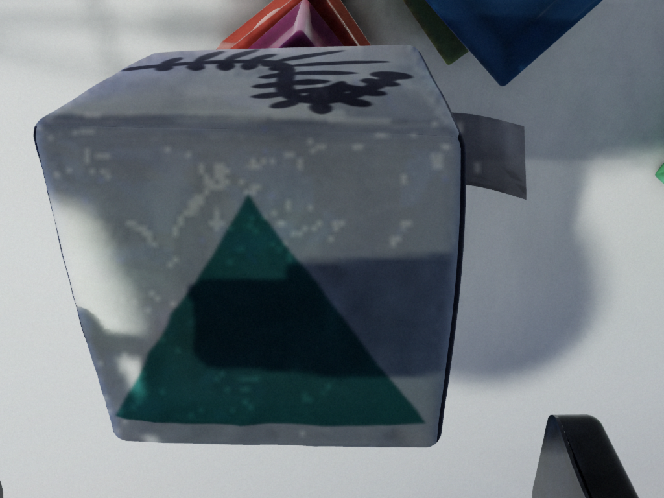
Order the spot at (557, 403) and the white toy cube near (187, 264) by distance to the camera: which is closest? Of the spot at (557, 403) and the white toy cube near (187, 264), the camera is closer to the white toy cube near (187, 264).
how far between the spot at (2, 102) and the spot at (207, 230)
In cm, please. The vector from the spot at (2, 102) to the spot at (207, 230) has a length of 23 cm.
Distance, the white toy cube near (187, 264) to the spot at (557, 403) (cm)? The real-world distance between the white toy cube near (187, 264) and the spot at (557, 403) is approximately 33 cm.
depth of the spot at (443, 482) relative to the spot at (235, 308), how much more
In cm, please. The difference in camera distance, the spot at (443, 482) minus the spot at (235, 308), is 30 cm.
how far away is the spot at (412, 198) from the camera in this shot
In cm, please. The spot at (412, 198) has a depth from the camera of 12 cm.
